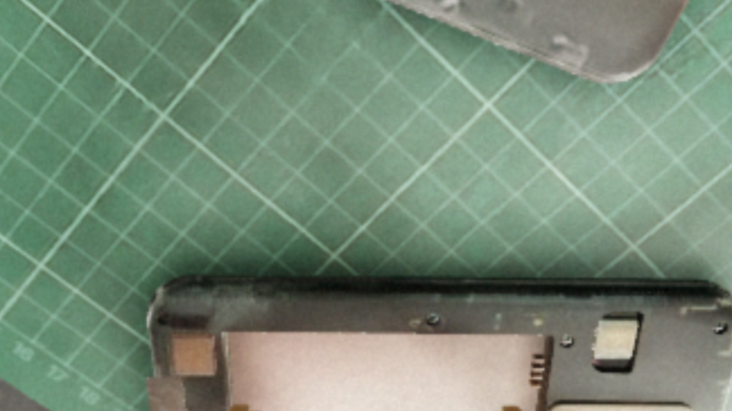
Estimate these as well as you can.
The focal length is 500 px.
Tell me the distance from the viewpoint to point column 645, row 285. (Unit: metres) No need to be exact.

0.12 metres

For this image, determine the depth of point column 297, row 305. (Unit: metres) No need to be exact.

0.12 metres

Could you tell me how far apart point column 645, row 285 and point column 46, row 59 really are (metres)? No need to be exact.

0.14 metres

Of point column 410, row 5 and point column 468, row 398, which sits deeper in the scene?

point column 468, row 398

